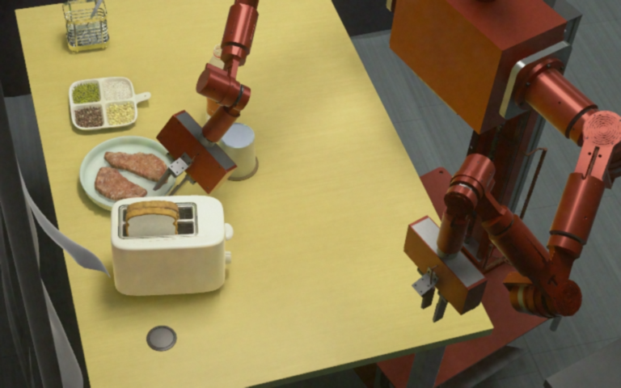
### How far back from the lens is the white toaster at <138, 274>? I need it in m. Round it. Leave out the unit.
2.1

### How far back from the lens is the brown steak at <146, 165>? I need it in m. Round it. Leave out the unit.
2.3

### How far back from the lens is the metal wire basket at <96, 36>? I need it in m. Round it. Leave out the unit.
2.6

